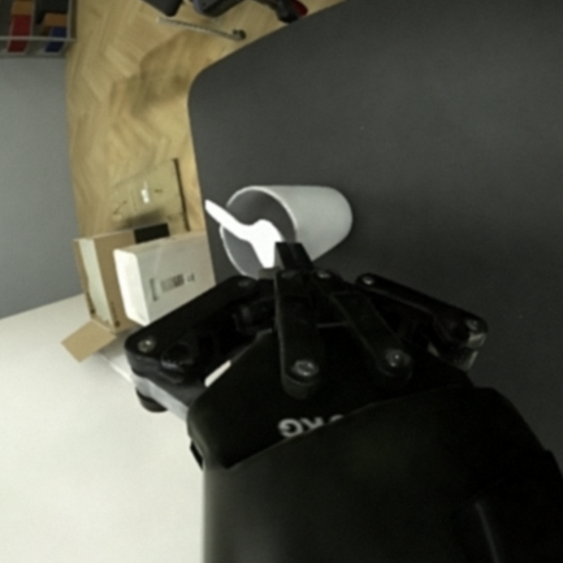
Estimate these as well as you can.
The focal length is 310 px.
Operator: How far into the scene is the white plastic spoon @ (269, 235), counting from the camera? [cm] A rough figure will do. Return JSON.
Robot: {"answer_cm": 20}
Operator: Depth reading at point (366, 207)? [cm] A rough figure will do. Return JSON.
Robot: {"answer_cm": 33}
Operator: How far off is point (427, 99) from the white plastic spoon @ (269, 235)? [cm] A rough figure will do. Return JSON.
Robot: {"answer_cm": 22}
Operator: I'm checking: point (37, 457) further than 200 cm from the camera? Return JSON.
Robot: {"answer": false}
Operator: How much more distant from the viewpoint is point (375, 5) than point (390, 536)? [cm] A rough figure will do. Return JSON.
Robot: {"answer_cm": 20}
Operator: Point (336, 79) closer than 13 cm to the lens? Return JSON.
Robot: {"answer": false}
